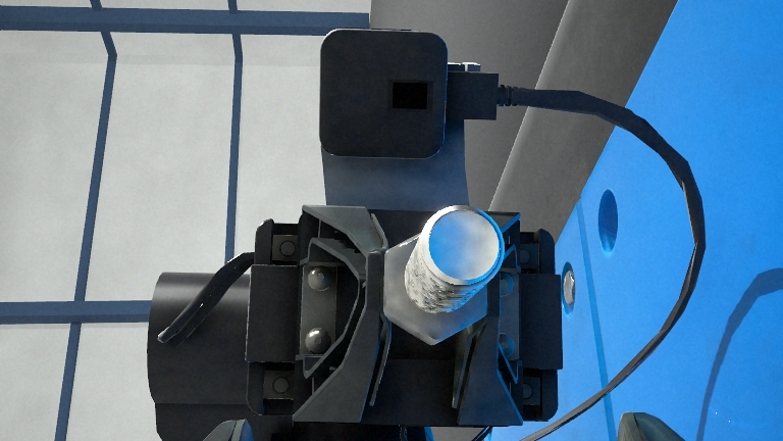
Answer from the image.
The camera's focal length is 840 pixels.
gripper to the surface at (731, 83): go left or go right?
right
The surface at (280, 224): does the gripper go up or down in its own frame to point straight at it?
down
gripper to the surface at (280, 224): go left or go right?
left
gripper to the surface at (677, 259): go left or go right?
right
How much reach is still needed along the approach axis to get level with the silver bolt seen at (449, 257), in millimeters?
57 millimeters
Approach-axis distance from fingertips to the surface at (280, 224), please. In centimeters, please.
18.0 centimeters
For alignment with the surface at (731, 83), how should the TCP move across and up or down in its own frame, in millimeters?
140 millimeters to the right / 51 millimeters down
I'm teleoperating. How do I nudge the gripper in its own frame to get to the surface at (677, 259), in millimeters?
136 millimeters to the right / 148 millimeters down / 286 millimeters forward
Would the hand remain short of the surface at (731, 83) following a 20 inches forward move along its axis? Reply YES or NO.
NO
